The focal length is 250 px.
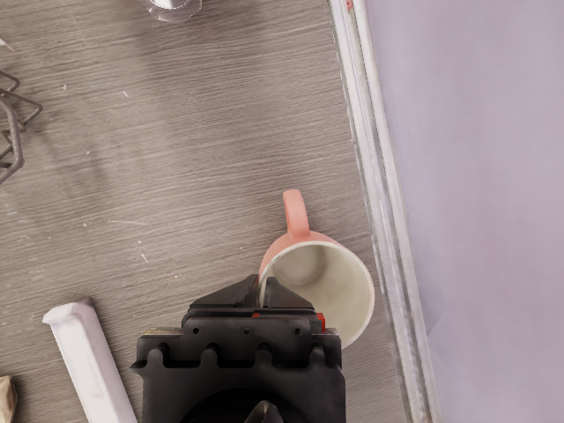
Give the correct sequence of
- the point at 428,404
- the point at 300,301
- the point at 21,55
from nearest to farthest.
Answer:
1. the point at 300,301
2. the point at 21,55
3. the point at 428,404

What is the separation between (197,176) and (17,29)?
0.709ft

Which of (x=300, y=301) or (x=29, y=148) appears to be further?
(x=29, y=148)

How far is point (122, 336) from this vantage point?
10.47 inches

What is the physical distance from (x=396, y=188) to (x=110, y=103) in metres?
0.33

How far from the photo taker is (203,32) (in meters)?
0.25

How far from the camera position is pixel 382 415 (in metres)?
0.30

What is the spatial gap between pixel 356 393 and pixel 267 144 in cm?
30.4

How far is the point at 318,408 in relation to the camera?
0.296ft

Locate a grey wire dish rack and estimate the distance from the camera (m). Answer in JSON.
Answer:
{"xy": [14, 146], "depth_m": 0.183}

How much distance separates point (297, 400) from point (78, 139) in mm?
297

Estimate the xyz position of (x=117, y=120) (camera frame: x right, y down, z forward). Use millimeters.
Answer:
(-165, -92, 251)

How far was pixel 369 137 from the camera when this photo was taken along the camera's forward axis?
31.2 cm

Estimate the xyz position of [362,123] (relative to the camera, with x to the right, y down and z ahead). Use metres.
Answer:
(0.091, -0.099, 0.282)

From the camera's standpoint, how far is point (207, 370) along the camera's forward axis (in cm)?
9.1

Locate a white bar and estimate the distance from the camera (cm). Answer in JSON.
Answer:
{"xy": [108, 407], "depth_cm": 24.6}

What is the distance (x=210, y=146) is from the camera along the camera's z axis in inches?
10.21

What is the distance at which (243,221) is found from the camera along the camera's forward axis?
0.27 meters

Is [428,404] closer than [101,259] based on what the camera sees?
No
